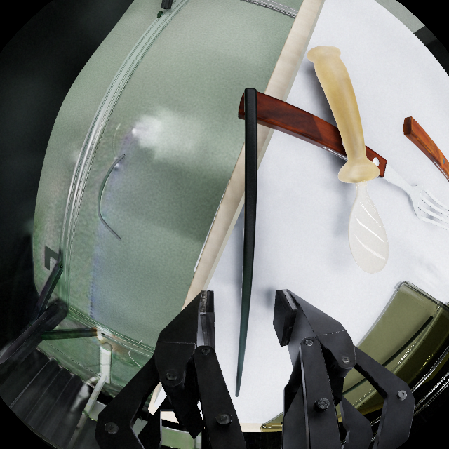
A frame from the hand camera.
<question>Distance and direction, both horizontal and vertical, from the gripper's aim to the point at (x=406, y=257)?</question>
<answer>right by 141 millimetres; up by 19 millimetres</answer>
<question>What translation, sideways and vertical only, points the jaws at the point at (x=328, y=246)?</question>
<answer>right by 52 millimetres; up by 33 millimetres</answer>
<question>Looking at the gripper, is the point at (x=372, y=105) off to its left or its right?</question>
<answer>right</answer>
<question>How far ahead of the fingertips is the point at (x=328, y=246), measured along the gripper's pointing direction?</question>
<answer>roughly 10 millimetres</answer>
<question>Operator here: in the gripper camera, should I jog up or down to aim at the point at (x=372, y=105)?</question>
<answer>up</answer>
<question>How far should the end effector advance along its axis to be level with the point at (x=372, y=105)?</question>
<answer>roughly 10 millimetres</answer>
